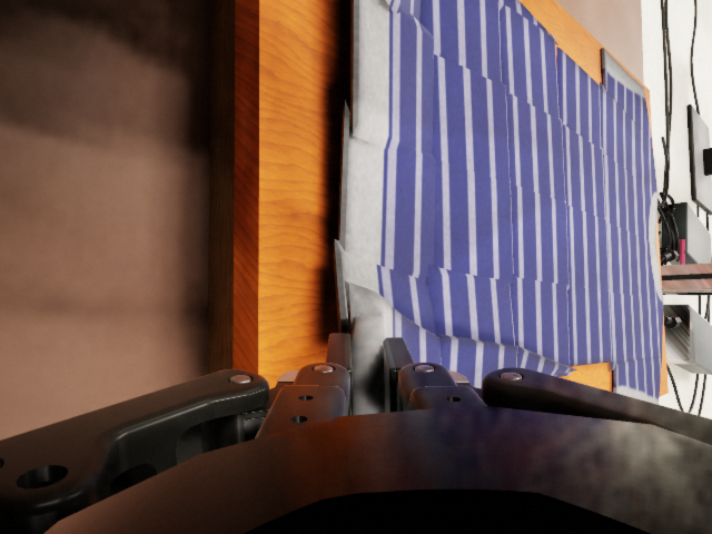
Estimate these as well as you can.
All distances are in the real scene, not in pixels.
How far is the spot at [235, 362] away from the spot at [21, 101]?
146 millimetres
Quick one: the spot at [235, 362] or the spot at [689, 61], which is farther out from the camera?
The spot at [689, 61]
Could you estimate how far the spot at [364, 1] is from the camera?
206 millimetres
